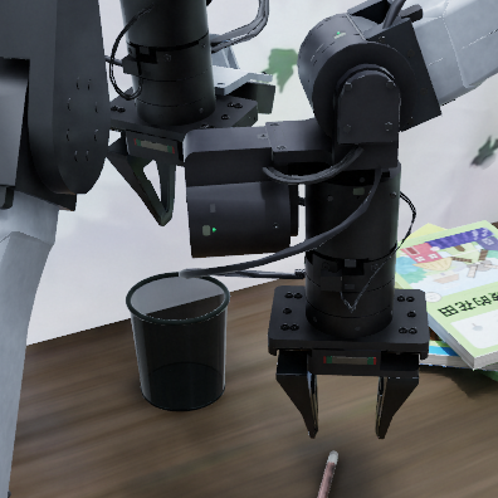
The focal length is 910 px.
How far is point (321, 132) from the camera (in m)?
0.524
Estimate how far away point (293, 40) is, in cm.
83.0
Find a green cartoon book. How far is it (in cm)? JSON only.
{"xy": [483, 307], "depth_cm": 86.9}
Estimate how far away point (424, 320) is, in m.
0.586
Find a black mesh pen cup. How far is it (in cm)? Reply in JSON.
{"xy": [174, 321], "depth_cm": 74.6}
